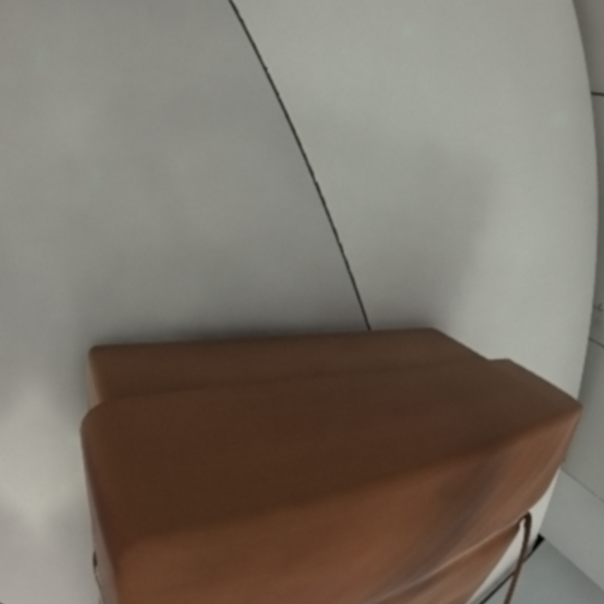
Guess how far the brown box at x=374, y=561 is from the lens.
Approximately 15.3 cm.
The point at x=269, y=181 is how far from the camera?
Approximately 24.3 cm.
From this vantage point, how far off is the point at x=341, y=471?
Approximately 13.8 cm.
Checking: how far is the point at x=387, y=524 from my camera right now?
Approximately 14.7 cm.
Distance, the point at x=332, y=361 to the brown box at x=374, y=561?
Approximately 12.3 cm.
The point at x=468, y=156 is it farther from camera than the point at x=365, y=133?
Yes.
